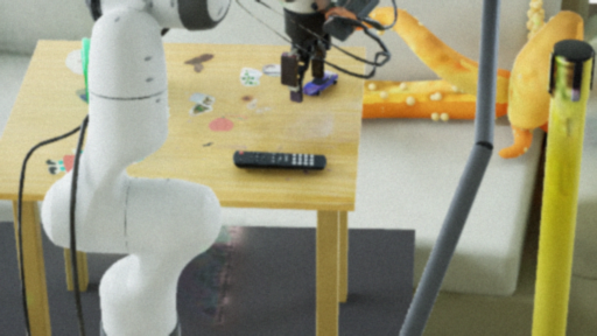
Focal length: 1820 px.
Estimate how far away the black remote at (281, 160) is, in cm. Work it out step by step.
Actual size ≈ 15.3 cm
Edge pixels: (233, 159), (326, 161)
Size in the image = √((326 − 233)² + (161 − 159)²) = 93 px
Depth = focal length × actual size ÷ size in the image = 1820 × 15.3 ÷ 93 = 299.4 cm
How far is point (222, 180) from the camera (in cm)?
297.9
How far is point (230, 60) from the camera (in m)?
3.301
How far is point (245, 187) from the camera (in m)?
2.962
